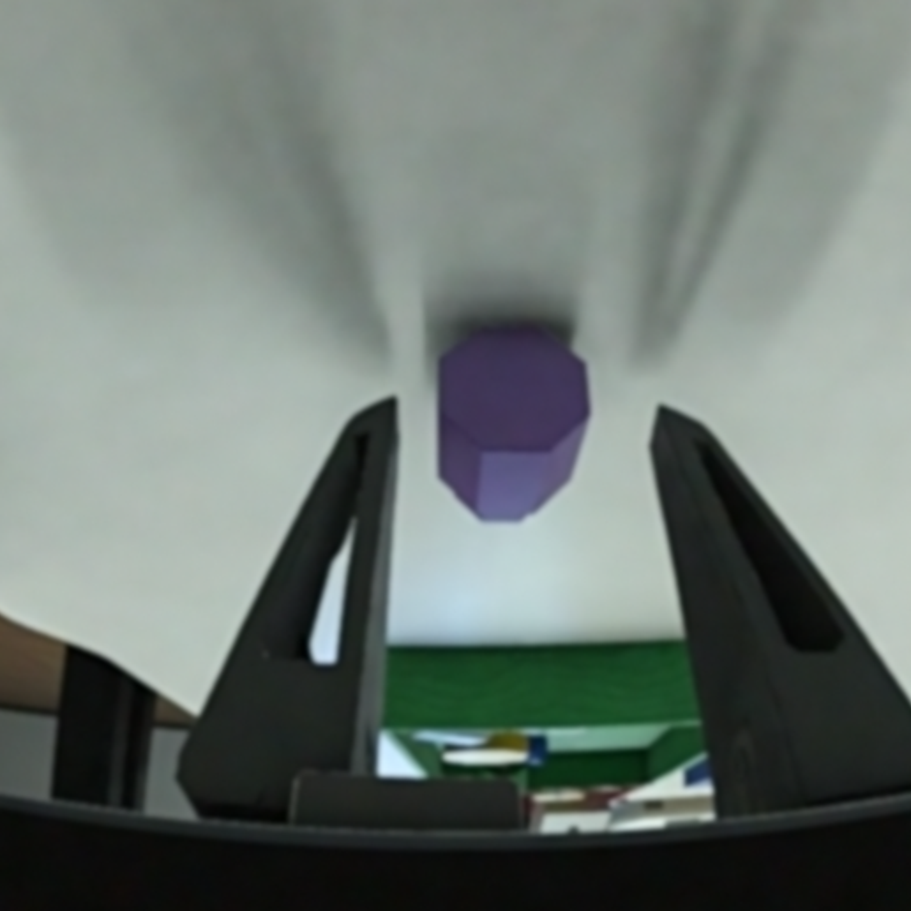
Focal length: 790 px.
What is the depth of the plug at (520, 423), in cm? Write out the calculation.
Physical size ≈ 2.3 cm
Endpoints: (436, 423), (589, 423)
Size in pixels = 589 - 436 = 153 px
Depth = focal length · physical size / size in pixels = 790 · 2.3 / 153 = 11.9 cm
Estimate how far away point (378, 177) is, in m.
0.097
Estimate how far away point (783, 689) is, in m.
0.075
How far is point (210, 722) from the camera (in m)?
0.071
